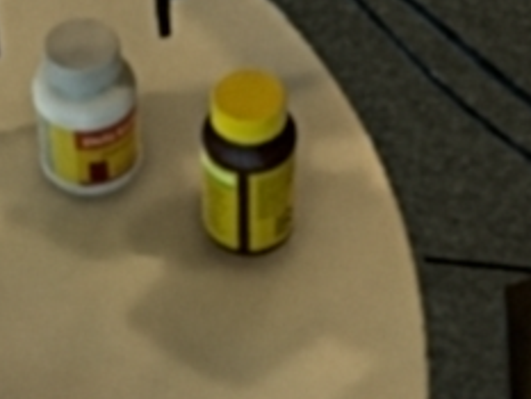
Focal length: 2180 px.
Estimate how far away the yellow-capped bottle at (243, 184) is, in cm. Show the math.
True size ≈ 4.9 cm
Edge pixels: (202, 184), (296, 184)
Size in pixels = 296 - 202 = 94 px
Depth = focal length × true size / size in pixels = 2180 × 4.9 / 94 = 113.6 cm
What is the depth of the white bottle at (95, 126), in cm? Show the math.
True size ≈ 5.4 cm
Edge pixels: (39, 131), (138, 123)
Size in pixels = √((138 - 39)² + (131 - 123)²) = 99 px
Depth = focal length × true size / size in pixels = 2180 × 5.4 / 99 = 118.9 cm
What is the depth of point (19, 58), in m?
1.27
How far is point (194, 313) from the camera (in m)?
1.16
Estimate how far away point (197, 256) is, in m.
1.18
